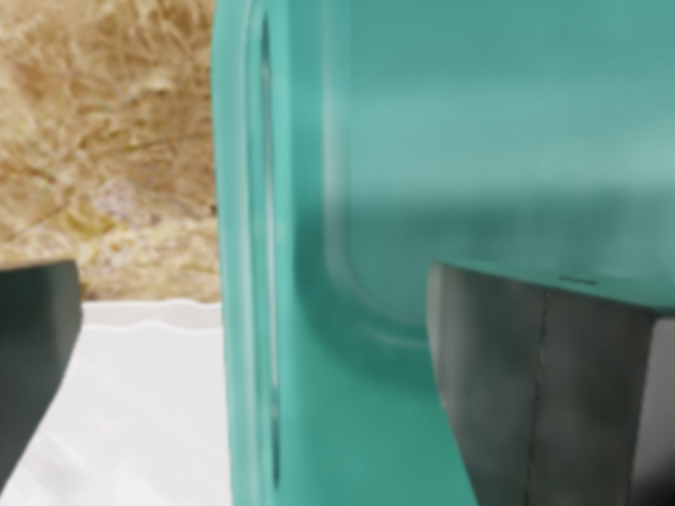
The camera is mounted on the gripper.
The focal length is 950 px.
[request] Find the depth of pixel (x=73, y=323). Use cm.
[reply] 13.6 centimetres.
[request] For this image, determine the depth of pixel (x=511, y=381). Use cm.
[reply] 9.7 centimetres.
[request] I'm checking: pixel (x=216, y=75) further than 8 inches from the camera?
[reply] No.
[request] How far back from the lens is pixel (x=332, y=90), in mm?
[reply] 248 millimetres.
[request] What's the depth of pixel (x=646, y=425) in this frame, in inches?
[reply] 2.7 inches.
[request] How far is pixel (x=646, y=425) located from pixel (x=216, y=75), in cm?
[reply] 5.8 centimetres.
